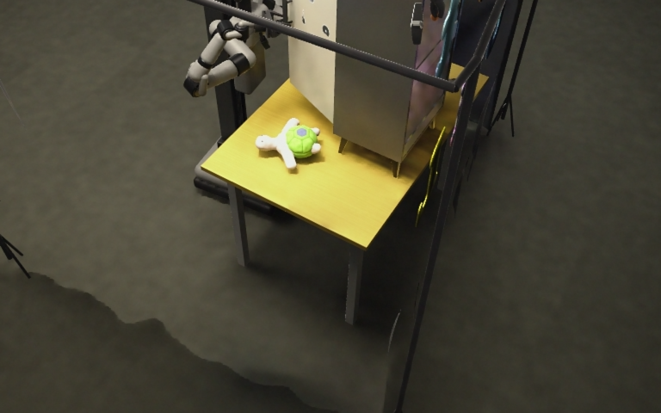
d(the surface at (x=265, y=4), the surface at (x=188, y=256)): 131 centimetres.
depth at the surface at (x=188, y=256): 359 centimetres.
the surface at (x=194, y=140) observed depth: 412 centimetres.
